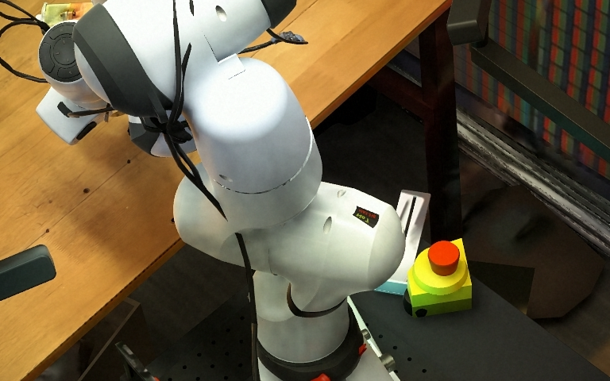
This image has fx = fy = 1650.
camera to the emergency stop button seen at x=435, y=274 distance pls
Measure in feet. No need to be exact. Return JSON. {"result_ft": 7}
The surface at x=512, y=225 nearer to the lens than the surface at x=55, y=336? Return JSON. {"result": false}
Is the gap between the camera and the surface at x=249, y=117 smaller than 10 feet? Return JSON. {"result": true}
Could you estimate how far the surface at x=303, y=48 is from the camera, in feet? No need to be exact. Return JSON. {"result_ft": 8}
